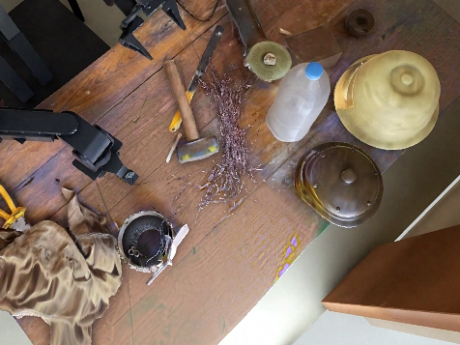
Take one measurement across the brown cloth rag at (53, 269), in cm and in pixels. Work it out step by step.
Real size: about 25.5 cm
Opposite edges: (0, 279), (119, 258)
Size in the image = sqrt((119 - 0)^2 + (279 - 258)^2) = 121 px
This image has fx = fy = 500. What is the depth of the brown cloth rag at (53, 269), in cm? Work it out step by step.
Depth = focal length * real size / size in the image = 500 * 25.5 / 121 = 105.4 cm
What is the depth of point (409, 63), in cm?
112.7
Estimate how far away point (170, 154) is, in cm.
121.1
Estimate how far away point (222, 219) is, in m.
1.161
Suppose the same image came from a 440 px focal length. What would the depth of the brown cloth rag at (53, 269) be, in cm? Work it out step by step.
Depth = focal length * real size / size in the image = 440 * 25.5 / 121 = 92.7 cm
